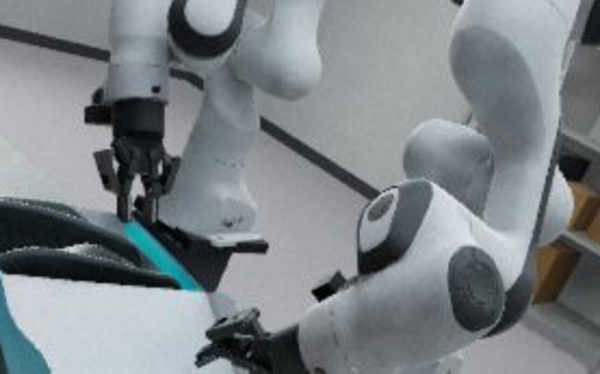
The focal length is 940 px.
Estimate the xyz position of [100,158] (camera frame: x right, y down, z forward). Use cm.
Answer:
(-27.7, -3.9, 130.7)

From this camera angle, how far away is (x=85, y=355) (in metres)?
1.02

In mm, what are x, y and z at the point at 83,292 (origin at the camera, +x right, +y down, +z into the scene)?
(-250, 122, 1075)

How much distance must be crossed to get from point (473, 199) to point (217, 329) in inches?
19.77

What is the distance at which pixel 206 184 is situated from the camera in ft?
5.37

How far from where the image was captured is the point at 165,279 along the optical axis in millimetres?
1204

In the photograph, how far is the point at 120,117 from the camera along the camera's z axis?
132.8 centimetres

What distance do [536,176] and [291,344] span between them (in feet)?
0.95

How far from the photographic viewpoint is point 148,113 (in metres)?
1.33

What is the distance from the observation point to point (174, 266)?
1.27m

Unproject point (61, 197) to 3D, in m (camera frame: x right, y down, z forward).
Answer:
(-0.407, 0.018, 1.600)

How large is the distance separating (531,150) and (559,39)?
0.11 meters

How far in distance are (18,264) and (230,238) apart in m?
0.67

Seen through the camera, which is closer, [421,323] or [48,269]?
[421,323]

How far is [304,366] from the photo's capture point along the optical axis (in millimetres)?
854

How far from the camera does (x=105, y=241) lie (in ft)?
4.13

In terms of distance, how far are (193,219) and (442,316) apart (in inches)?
37.06

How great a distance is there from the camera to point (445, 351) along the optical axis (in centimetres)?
77.7

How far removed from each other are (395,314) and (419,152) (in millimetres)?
592
